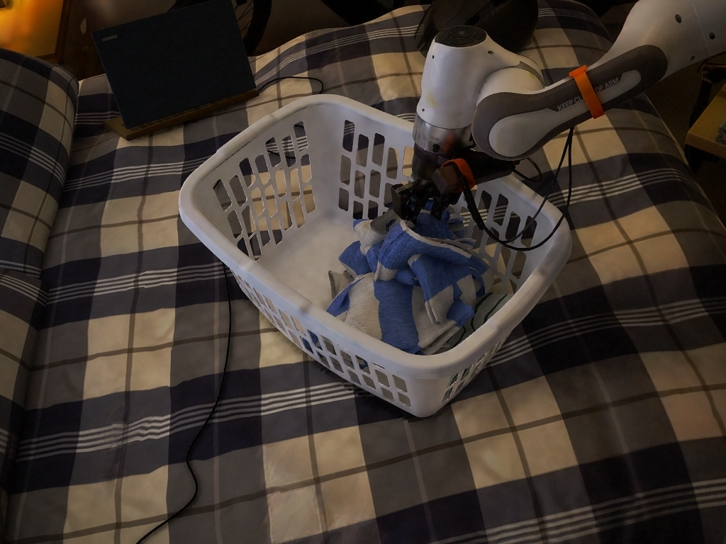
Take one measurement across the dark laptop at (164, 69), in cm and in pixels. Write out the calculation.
True size ≈ 32.1 cm
Edges: (110, 86), (244, 46)
Size in the image = √((244 - 110)² + (86 - 46)²) = 140 px
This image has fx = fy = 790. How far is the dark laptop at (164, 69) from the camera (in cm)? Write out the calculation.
Depth = focal length × true size / size in the image = 790 × 32.1 / 140 = 181.1 cm
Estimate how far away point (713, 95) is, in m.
2.656
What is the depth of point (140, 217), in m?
1.616
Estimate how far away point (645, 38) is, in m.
1.003
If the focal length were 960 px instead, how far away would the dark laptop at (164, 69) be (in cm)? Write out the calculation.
Depth = focal length × true size / size in the image = 960 × 32.1 / 140 = 220.1 cm
